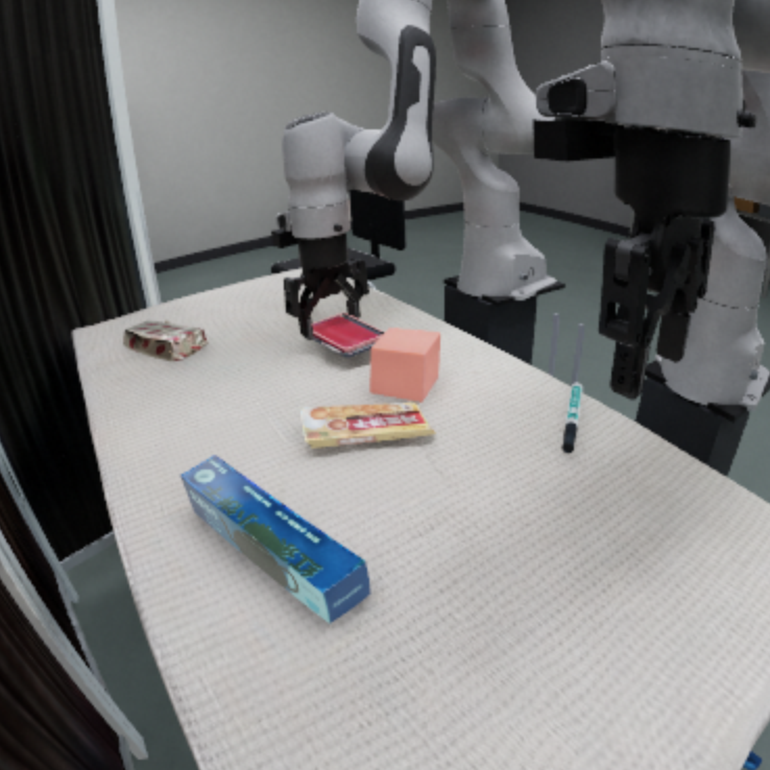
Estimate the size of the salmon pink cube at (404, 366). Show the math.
Actual size: about 9.3 cm
Endpoints: (402, 398), (408, 329)
Size in pixels = sqrt((408 - 402)^2 + (398 - 329)^2) = 69 px
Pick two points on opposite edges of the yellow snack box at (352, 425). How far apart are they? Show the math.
Actual size: about 14.6 cm
Endpoints: (303, 428), (427, 421)
Size in pixels = sqrt((427 - 303)^2 + (428 - 421)^2) = 124 px
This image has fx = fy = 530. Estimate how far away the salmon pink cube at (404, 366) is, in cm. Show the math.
Depth = focal length * actual size / size in pixels = 530 * 9.3 / 69 = 71.4 cm
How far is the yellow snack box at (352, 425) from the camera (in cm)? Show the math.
Depth = focal length * actual size / size in pixels = 530 * 14.6 / 124 = 62.4 cm
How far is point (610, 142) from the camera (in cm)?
29.5
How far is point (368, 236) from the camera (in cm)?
209.6
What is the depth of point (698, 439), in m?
0.611
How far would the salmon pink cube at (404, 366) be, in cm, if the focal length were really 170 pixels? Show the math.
Depth = focal length * actual size / size in pixels = 170 * 9.3 / 69 = 22.9 cm
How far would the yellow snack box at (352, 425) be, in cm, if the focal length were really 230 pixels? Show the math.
Depth = focal length * actual size / size in pixels = 230 * 14.6 / 124 = 27.1 cm
